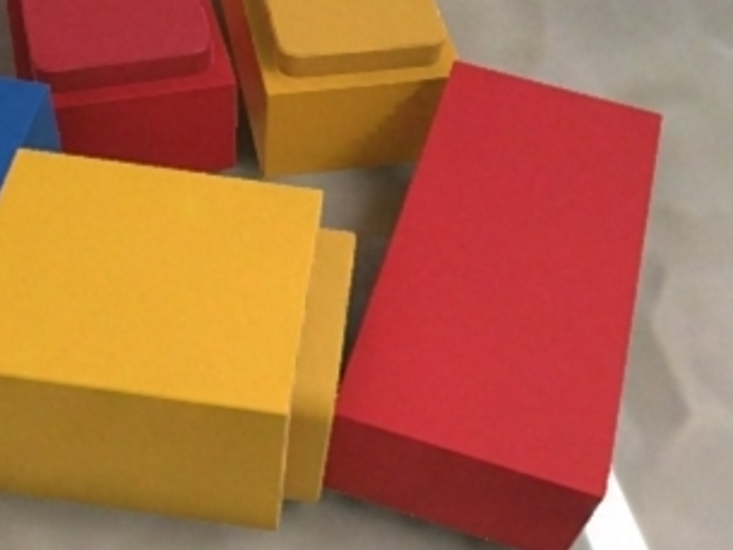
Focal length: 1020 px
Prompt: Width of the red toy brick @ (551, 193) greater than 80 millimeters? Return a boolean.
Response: false

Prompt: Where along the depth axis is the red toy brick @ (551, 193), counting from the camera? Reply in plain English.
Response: The red toy brick @ (551, 193) has a depth from the camera of 139 millimeters.

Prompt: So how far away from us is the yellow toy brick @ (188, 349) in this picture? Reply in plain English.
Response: The photo places the yellow toy brick @ (188, 349) at a depth of 111 millimeters.

